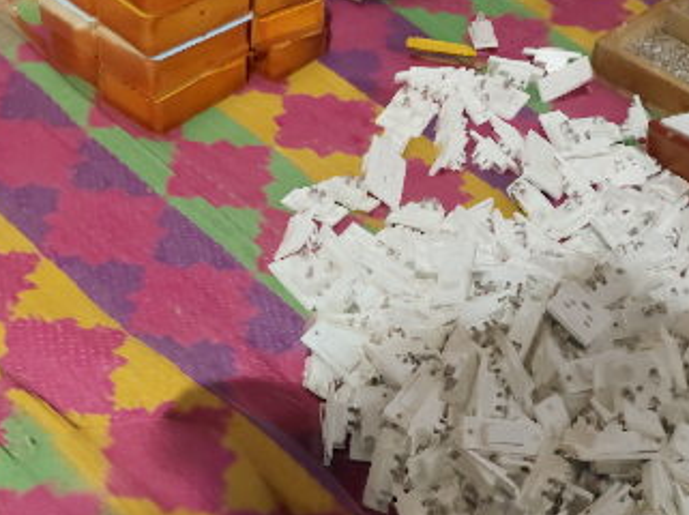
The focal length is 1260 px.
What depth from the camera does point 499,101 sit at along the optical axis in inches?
47.47

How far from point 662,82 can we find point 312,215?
1.282ft

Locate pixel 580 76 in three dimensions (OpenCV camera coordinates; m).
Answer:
(0.226, -0.172, 1.210)

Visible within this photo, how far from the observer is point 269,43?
118.6cm

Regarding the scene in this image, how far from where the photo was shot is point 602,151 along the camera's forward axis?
1132mm

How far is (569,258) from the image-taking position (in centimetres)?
97.4

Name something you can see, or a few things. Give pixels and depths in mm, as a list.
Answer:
- screw box [677, 61]: 1275 mm

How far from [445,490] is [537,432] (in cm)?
7.6

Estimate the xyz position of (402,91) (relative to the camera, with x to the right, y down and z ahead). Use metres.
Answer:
(0.055, -0.155, 1.193)

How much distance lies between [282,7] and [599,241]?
367 mm

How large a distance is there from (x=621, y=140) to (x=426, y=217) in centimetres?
24.9

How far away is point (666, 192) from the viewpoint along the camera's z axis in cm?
107.1

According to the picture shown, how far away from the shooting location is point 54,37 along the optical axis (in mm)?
1193

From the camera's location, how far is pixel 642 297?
0.965 meters

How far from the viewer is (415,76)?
3.963 feet
